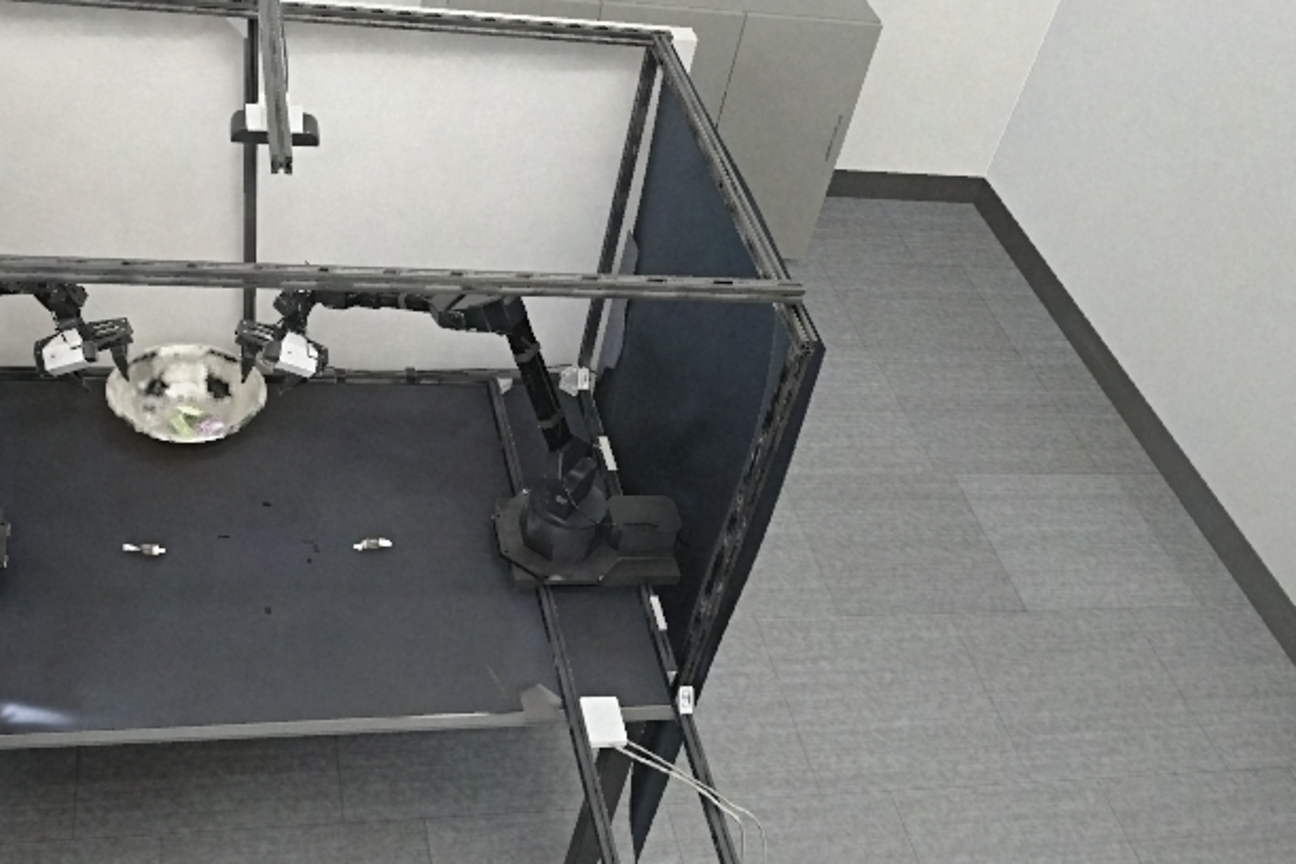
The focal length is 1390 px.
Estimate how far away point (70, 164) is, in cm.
209.5
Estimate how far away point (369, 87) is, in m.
2.089
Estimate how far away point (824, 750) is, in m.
3.005
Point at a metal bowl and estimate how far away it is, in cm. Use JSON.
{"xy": [193, 375], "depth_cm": 234.9}
